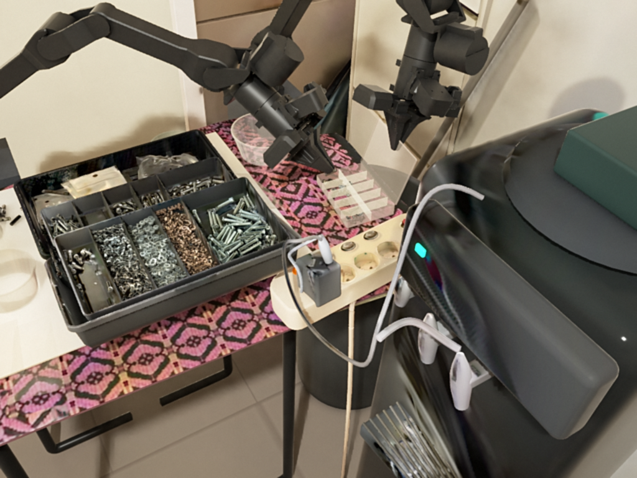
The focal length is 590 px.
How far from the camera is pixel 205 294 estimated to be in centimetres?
78.6

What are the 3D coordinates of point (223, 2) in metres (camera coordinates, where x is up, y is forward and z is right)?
(0.658, 1.653, -0.264)

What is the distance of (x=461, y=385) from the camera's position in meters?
0.641

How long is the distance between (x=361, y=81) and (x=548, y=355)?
4.519 feet

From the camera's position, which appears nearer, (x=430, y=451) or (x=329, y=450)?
(x=430, y=451)

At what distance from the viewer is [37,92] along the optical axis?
156.7 cm

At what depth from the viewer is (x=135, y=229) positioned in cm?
82.2

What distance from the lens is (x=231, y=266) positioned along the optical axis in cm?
79.3

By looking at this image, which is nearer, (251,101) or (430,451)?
(430,451)

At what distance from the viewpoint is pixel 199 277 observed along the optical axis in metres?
0.772

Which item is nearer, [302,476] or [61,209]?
[61,209]

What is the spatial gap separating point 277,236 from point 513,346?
38.8 cm

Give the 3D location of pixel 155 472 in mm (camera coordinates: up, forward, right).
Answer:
(-578, 1472, -404)

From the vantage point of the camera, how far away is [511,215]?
0.627 m

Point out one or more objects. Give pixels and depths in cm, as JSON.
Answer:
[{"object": "clear small parts organizer", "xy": [378, 191], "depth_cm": 106.2}]

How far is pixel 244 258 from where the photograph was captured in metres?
0.794

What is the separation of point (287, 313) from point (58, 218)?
0.368m

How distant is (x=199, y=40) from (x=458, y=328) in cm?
61.6
